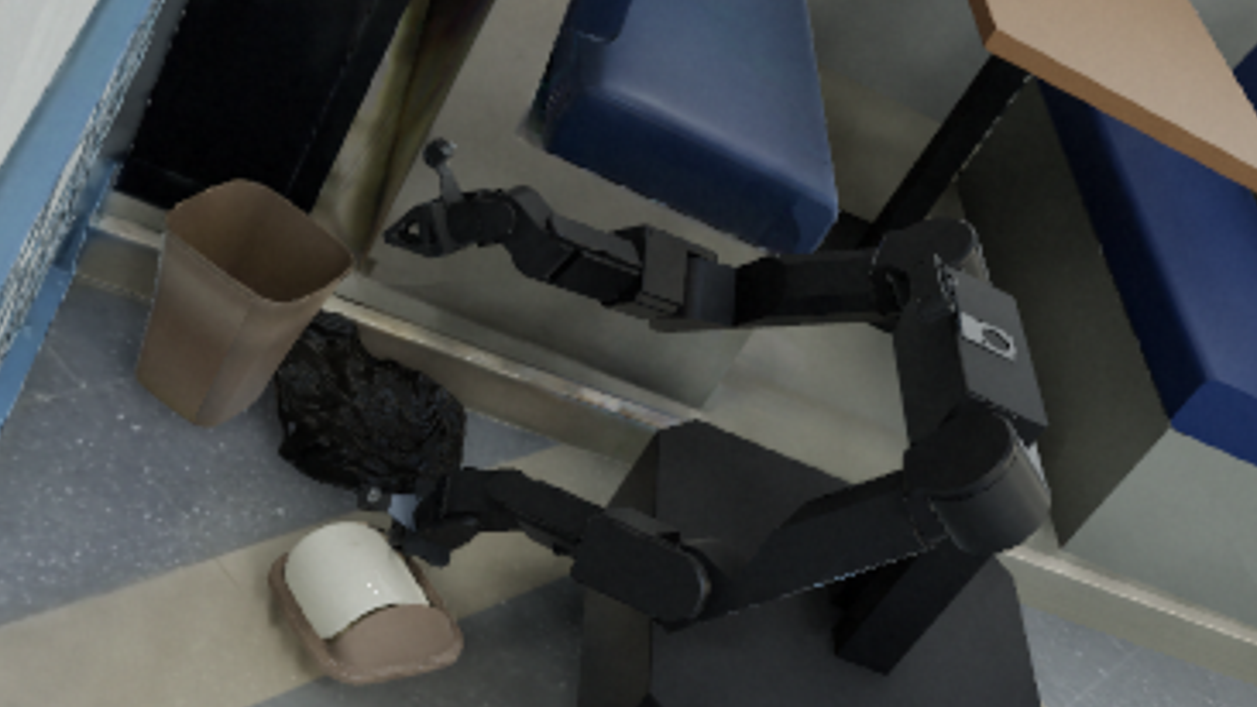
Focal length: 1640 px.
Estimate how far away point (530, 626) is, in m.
2.214
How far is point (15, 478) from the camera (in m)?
1.939
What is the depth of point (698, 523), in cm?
216.5
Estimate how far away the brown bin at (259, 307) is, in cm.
212.4
